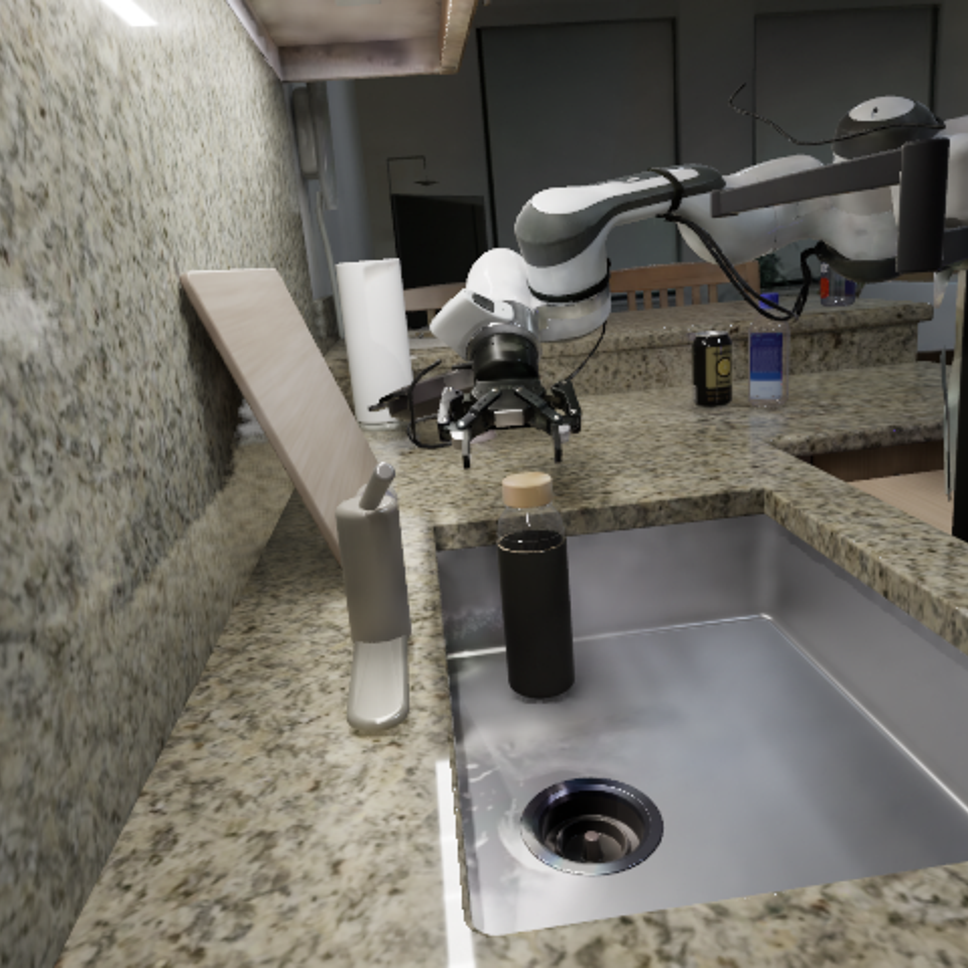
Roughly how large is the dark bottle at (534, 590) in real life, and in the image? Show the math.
True size ≈ 20.1 cm
Edge pixels: (528, 508), (544, 697)
Size in pixels = √((544 - 528)² + (697 - 508)²) = 190 px
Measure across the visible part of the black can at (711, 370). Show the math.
True size ≈ 12.9 cm
Edge pixels: (711, 330), (711, 409)
Size in pixels = 409 - 330 = 79 px
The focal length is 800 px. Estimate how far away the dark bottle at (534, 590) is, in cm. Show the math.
Depth = focal length · true size / size in pixels = 800 · 20.1 / 190 = 84.6 cm
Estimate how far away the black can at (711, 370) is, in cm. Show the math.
Depth = focal length · true size / size in pixels = 800 · 12.9 / 79 = 130.6 cm
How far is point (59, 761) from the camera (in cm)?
36.6
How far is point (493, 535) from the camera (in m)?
0.889
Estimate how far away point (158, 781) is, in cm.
46.5
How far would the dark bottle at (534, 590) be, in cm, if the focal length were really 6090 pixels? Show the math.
Depth = focal length · true size / size in pixels = 6090 · 20.1 / 190 = 644.3 cm
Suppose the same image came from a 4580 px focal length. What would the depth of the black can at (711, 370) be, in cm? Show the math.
Depth = focal length · true size / size in pixels = 4580 · 12.9 / 79 = 747.9 cm
